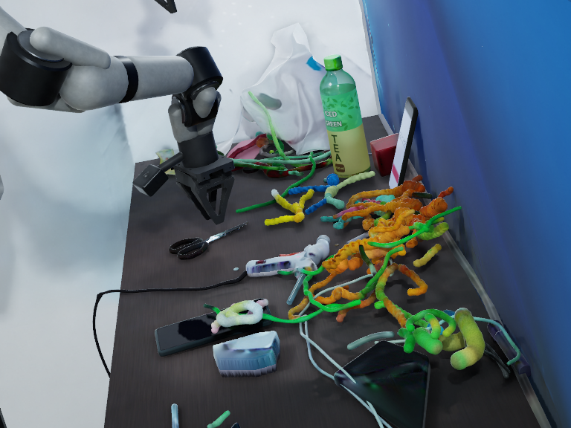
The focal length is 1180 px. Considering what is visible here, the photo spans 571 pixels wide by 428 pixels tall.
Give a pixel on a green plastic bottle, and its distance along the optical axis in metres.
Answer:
[339, 96], 1.962 metres

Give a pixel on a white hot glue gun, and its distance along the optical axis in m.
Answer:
(291, 262), 1.697 m

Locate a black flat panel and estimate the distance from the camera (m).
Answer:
(391,368), 1.381 m

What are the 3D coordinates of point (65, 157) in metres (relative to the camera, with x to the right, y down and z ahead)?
(-0.432, -0.112, 2.309)

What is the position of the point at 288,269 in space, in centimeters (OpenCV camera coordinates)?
(0.5, 8.0, 170.0)

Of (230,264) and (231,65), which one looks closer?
(230,264)

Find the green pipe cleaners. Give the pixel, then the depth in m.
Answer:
(330, 308), 1.520 m

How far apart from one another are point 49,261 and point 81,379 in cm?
28.0

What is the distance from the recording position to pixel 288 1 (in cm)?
223.9

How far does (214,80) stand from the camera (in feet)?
5.524

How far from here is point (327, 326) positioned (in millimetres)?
1541

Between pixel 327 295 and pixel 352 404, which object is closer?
pixel 352 404

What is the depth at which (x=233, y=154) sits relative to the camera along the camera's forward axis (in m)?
2.218

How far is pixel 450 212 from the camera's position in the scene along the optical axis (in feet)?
5.058

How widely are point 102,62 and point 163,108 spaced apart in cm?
78.1

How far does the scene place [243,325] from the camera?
1561 mm

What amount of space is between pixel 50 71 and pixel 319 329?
18.72 inches

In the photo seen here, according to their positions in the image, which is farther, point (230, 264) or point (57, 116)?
point (57, 116)

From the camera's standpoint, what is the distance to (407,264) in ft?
5.461

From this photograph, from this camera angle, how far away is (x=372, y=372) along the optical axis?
4.534 ft

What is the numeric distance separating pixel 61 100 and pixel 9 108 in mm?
782
